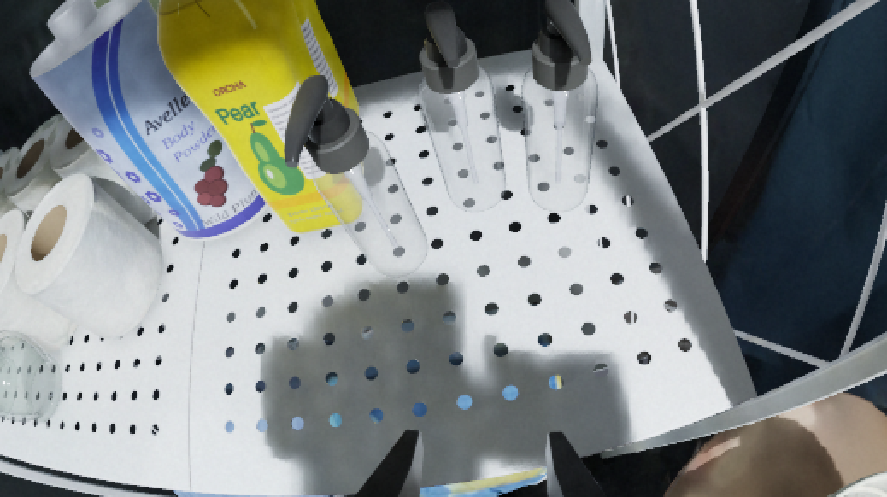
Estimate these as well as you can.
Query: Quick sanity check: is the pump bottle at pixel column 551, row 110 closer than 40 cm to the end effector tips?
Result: yes
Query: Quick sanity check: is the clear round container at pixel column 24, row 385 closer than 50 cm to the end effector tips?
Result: yes
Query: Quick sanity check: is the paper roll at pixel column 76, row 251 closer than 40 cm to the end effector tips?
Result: yes
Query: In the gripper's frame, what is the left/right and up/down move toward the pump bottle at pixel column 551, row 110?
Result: 2.9 cm to the right, 6.9 cm up
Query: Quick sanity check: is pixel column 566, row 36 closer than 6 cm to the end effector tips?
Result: no
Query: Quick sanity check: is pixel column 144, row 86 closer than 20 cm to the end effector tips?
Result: no
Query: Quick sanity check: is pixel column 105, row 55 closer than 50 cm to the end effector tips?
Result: yes
